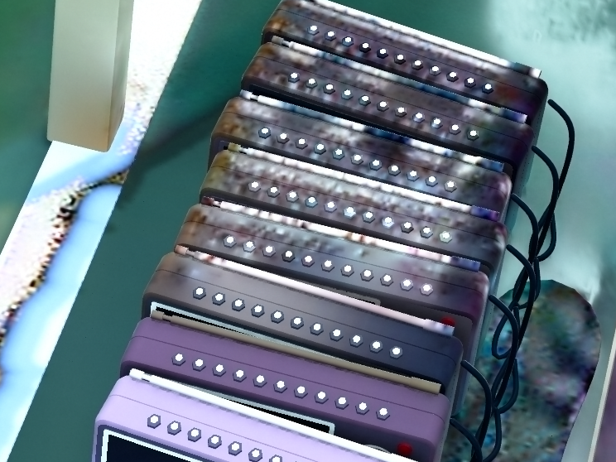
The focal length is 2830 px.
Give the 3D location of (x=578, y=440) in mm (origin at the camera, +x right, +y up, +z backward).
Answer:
(139, -107, -1453)

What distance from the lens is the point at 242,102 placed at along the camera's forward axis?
4.913ft

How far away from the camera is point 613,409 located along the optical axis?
8.040 feet

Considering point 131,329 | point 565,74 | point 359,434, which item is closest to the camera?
point 359,434

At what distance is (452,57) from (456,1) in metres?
0.17

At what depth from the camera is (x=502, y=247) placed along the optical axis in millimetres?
1441

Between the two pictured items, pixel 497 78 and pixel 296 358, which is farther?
pixel 497 78

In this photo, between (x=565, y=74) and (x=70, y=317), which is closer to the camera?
(x=70, y=317)

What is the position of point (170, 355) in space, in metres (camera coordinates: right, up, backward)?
(-0.066, -0.060, -1.356)

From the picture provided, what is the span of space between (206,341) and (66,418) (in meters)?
0.10

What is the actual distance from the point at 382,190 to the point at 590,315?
0.14m

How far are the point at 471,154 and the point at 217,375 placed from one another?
0.735 feet

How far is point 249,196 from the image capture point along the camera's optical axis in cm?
144.5

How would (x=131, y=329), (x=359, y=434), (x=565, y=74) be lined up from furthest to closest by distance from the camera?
(x=565, y=74) > (x=131, y=329) > (x=359, y=434)

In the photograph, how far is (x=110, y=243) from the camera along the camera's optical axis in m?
1.52

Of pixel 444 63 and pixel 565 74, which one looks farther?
pixel 565 74

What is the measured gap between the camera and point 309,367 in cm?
136.0

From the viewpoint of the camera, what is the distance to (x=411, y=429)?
1337mm

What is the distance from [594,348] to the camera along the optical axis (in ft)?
4.92

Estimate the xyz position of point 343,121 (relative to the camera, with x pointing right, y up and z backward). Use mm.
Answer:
(19, 58, -1491)

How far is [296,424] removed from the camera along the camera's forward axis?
132.9 centimetres

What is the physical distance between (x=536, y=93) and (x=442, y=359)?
21.8 cm

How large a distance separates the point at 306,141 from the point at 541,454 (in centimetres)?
20.4
